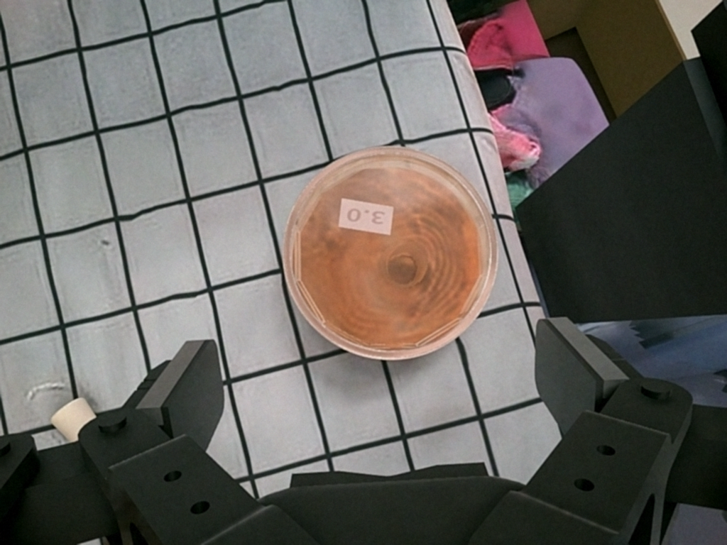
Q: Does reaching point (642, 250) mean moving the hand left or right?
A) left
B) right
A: B)
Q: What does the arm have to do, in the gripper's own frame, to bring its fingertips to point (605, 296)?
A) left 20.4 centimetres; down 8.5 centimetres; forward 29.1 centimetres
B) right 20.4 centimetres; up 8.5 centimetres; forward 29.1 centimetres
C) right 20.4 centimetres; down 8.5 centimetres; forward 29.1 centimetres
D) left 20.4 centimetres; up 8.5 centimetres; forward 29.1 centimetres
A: C)
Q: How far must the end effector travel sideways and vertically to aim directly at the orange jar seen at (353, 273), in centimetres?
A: Left 0.7 centimetres; up 0.4 centimetres.
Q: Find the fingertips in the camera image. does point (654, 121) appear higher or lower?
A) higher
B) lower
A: A)
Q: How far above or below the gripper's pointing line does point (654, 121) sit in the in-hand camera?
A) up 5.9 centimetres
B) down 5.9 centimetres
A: A)
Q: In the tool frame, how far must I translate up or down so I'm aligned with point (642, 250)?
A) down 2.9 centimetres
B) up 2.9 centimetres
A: A)
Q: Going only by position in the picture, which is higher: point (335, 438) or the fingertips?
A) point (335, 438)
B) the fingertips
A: B)
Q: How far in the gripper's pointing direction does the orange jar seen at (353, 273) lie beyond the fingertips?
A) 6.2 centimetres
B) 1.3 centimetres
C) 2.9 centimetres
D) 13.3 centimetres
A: A)
